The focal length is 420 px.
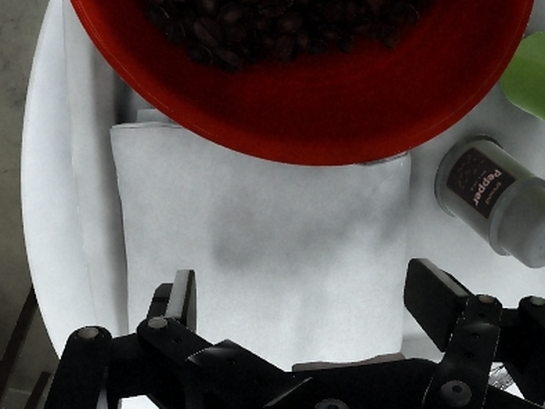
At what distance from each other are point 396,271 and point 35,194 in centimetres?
18.7

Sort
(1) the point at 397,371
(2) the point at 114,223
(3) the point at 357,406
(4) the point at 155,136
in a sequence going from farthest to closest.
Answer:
(2) the point at 114,223 > (4) the point at 155,136 > (1) the point at 397,371 > (3) the point at 357,406

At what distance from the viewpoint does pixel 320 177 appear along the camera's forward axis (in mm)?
145

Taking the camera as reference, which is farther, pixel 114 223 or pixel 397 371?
pixel 114 223

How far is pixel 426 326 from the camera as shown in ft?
0.475

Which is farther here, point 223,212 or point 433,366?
point 223,212

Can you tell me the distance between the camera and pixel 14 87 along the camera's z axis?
0.801 m

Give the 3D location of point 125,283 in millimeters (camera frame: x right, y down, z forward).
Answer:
(-75, 42, 201)

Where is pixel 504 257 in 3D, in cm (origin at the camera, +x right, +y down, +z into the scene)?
(15.2, 3.6, 24.3)

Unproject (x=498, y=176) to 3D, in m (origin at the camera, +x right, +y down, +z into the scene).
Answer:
(0.103, -0.011, 0.169)

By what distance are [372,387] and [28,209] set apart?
18.3cm

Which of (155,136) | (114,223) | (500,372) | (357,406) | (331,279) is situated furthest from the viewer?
(500,372)

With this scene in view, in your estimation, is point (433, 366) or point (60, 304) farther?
point (60, 304)

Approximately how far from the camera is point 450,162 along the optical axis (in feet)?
0.651

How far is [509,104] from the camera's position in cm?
19.4

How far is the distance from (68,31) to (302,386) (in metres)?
0.137

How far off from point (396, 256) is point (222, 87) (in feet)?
0.405

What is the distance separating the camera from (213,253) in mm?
180

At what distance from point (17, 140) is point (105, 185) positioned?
0.892 m

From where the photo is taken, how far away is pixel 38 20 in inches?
29.26

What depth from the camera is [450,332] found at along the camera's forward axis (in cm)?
13.0

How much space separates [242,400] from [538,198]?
0.482 feet

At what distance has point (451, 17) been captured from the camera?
5.52 inches
